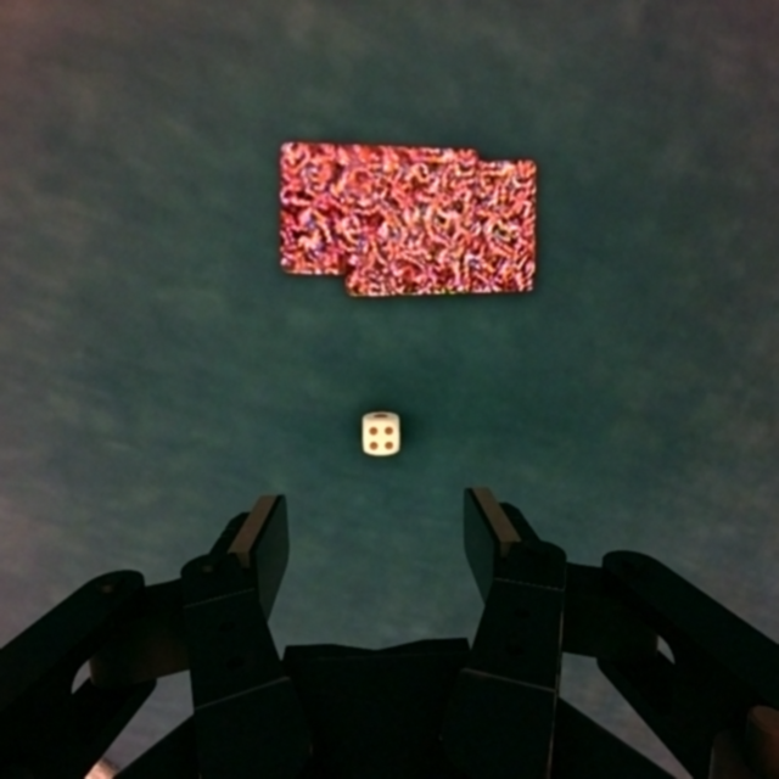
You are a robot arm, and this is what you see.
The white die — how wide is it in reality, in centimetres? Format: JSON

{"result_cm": 1.7}

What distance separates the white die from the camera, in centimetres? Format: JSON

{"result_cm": 23.3}

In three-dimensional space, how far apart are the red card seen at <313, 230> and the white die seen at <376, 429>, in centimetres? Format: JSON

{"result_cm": 9.4}

